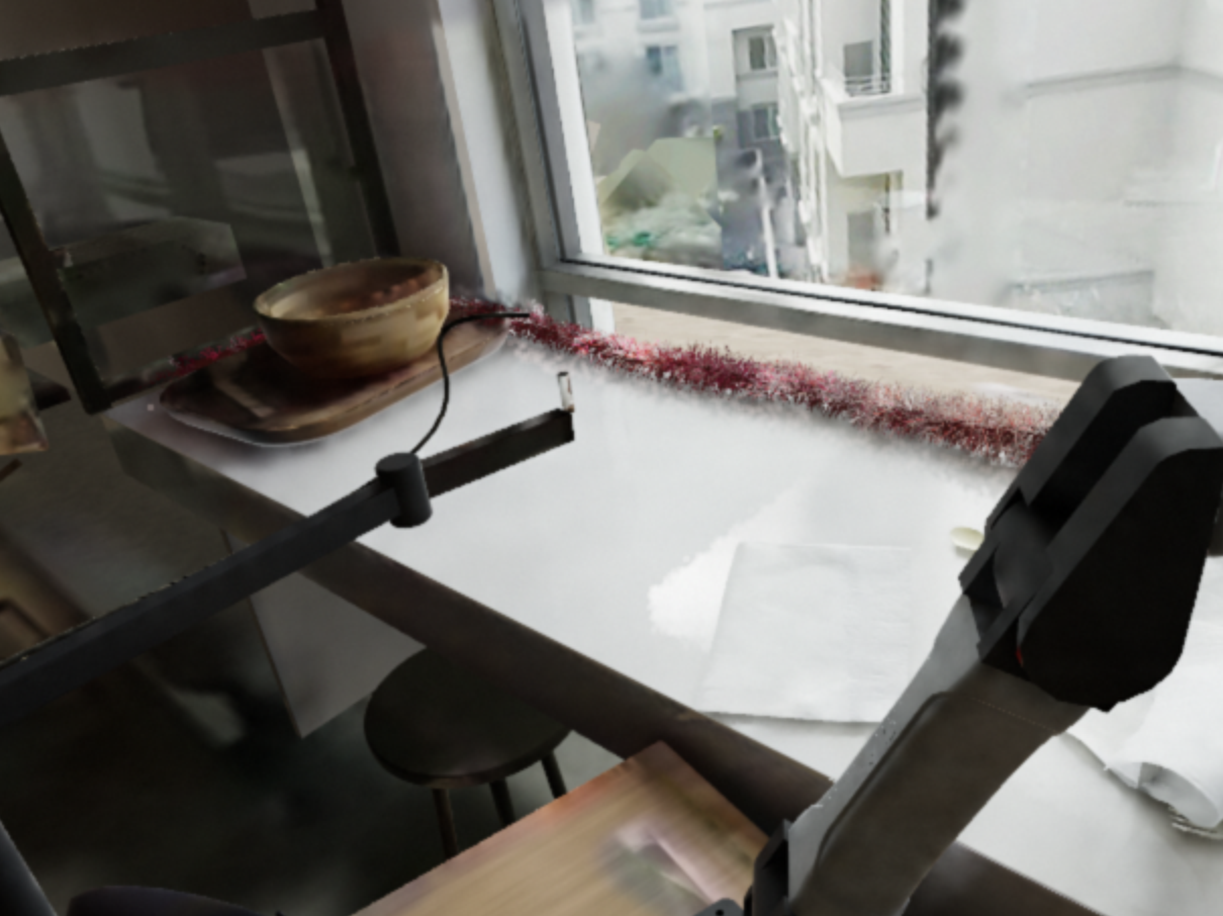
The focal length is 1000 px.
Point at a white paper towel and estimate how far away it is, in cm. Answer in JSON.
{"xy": [831, 619], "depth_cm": 96.5}
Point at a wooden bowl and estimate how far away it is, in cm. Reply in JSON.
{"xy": [348, 328], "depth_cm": 160.0}
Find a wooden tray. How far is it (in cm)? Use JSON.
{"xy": [259, 407], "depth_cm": 163.0}
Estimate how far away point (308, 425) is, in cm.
146.6
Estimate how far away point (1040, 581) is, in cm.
41.5
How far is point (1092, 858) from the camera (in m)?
0.698
